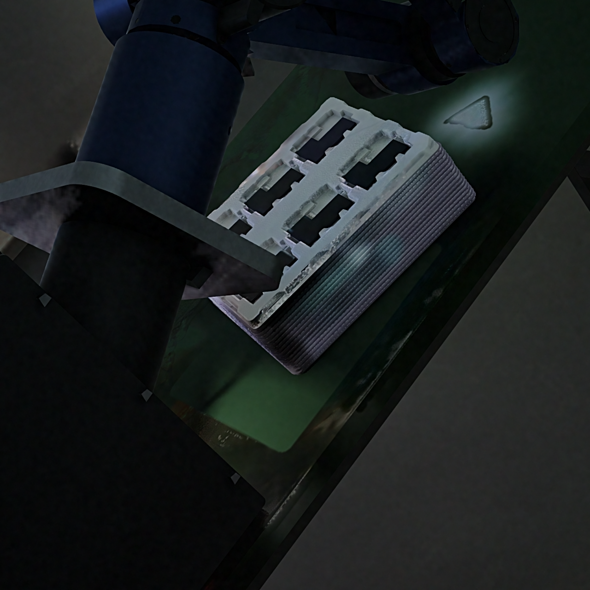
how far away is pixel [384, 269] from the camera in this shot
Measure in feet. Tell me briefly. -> About 4.8 ft.
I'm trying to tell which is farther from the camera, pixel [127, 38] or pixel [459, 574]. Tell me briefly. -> It would be pixel [459, 574].
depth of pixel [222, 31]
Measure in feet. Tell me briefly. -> Close to 2.6 ft.
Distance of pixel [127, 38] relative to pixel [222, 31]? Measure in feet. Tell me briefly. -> Approximately 0.2 ft.
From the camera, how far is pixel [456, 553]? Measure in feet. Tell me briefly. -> Approximately 7.0 ft.
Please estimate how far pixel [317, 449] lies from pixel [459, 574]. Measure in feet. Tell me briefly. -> 2.9 ft
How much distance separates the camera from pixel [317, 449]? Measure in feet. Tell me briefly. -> Its depth is about 4.4 ft.
